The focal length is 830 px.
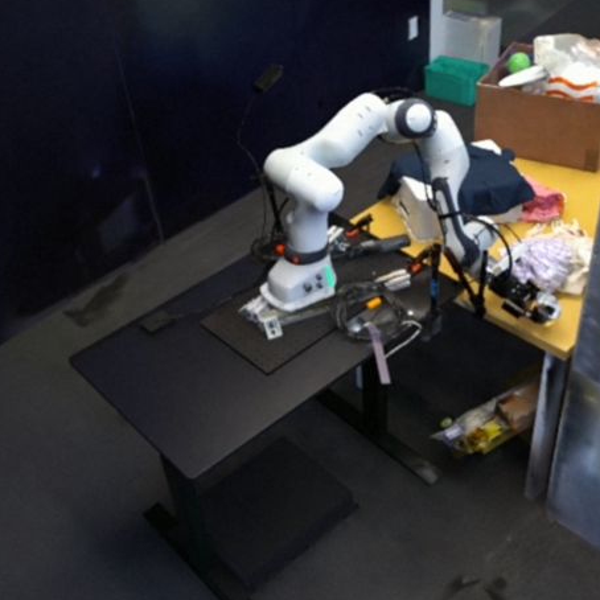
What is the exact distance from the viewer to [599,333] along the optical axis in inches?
86.74

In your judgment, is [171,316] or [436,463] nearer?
[171,316]

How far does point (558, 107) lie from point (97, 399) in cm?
207.3

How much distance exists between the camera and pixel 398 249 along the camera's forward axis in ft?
8.405

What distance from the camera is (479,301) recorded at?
213.3cm

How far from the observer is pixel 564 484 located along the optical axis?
262.4 centimetres

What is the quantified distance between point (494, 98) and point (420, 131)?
956 millimetres

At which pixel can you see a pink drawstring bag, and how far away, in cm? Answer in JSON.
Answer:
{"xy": [549, 200], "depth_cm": 278.4}

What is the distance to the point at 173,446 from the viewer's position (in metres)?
2.045

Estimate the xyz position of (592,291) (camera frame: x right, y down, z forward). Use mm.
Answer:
(751, -21, 2149)

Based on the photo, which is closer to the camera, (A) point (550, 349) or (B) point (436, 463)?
(A) point (550, 349)

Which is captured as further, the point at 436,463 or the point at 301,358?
the point at 436,463

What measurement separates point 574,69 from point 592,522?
4.966 ft

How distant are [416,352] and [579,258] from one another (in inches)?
40.72

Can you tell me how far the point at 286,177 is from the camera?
216.3cm

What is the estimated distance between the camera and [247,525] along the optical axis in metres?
2.673

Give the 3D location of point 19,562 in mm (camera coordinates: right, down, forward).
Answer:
(-958, 895, 2788)

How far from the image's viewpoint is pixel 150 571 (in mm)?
2720
